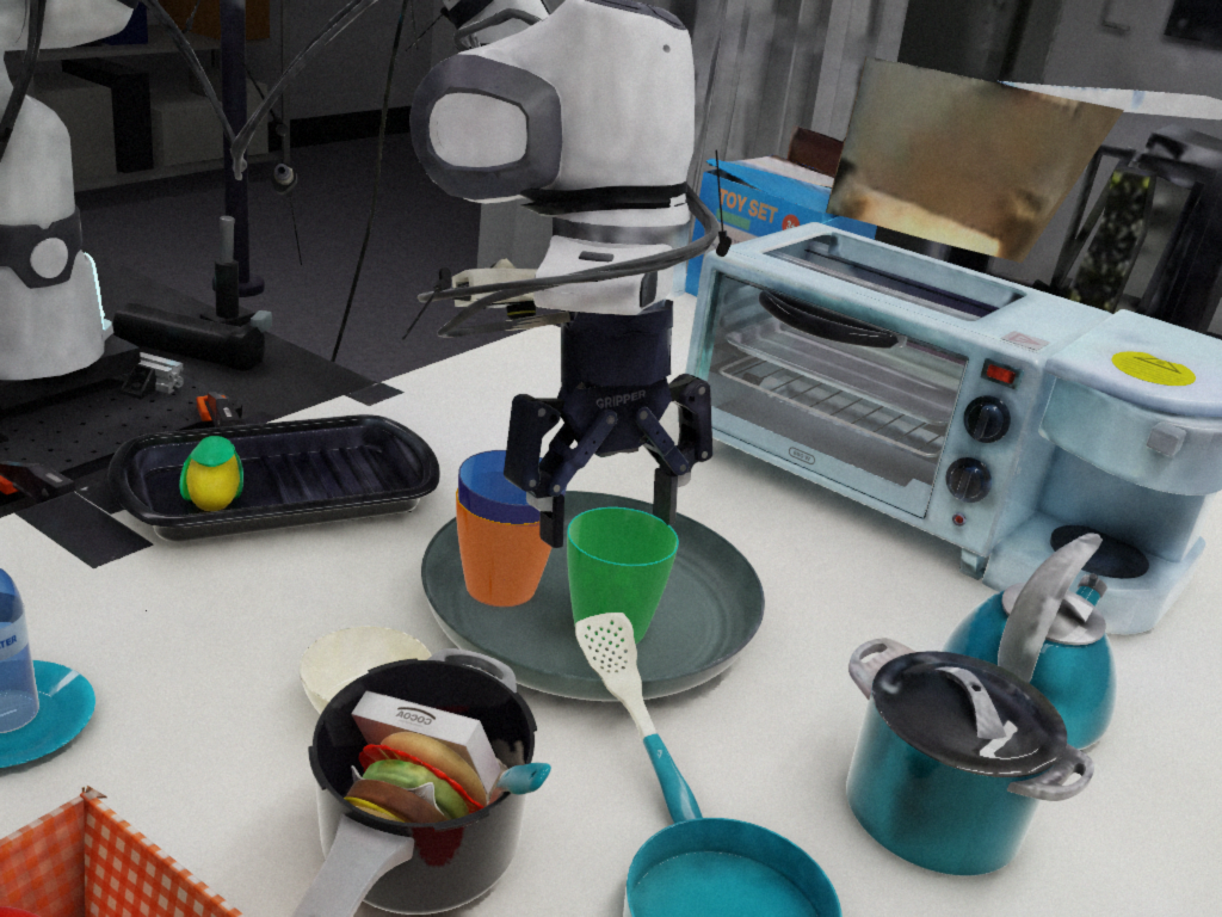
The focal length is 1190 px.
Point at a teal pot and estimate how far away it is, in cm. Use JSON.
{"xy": [886, 787], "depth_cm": 68.9}
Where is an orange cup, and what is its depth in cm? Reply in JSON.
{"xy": [498, 567], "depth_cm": 84.0}
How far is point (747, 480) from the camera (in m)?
1.11
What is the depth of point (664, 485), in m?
0.84
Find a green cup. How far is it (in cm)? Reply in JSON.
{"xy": [619, 571], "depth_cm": 79.1}
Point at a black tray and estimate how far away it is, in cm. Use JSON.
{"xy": [352, 466], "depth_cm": 103.3}
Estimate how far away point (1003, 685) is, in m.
0.72
